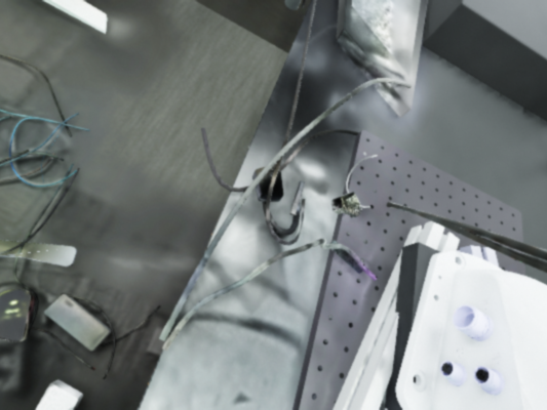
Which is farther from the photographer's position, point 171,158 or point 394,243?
point 171,158

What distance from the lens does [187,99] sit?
1.202 m

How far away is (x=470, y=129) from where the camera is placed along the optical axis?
535 millimetres

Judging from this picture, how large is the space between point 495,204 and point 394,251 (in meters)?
0.227

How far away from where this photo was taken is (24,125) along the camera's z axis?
3.187 ft

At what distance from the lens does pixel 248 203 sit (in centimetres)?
34.6

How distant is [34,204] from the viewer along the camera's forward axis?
0.902 metres

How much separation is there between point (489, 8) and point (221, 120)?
0.920 metres

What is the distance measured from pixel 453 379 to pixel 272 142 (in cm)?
30.3

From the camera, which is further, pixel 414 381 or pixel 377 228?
pixel 377 228

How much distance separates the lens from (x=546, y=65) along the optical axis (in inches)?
21.17

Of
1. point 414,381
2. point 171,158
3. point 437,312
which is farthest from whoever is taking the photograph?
point 171,158

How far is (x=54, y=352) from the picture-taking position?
0.796 meters

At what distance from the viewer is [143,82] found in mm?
1166

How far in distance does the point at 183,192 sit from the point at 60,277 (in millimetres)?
441

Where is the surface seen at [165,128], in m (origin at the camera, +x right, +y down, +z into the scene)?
(-0.413, -0.293, 1.128)

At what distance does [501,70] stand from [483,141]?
0.160 metres

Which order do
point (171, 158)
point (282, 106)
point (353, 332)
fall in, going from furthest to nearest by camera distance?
point (171, 158)
point (282, 106)
point (353, 332)

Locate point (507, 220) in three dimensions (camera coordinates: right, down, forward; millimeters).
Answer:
(367, 25, 463)

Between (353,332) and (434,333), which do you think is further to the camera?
(353,332)

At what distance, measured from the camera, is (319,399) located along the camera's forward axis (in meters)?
0.286

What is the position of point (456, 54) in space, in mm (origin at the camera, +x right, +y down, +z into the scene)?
(353, -291, 569)

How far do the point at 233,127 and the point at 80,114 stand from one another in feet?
1.796
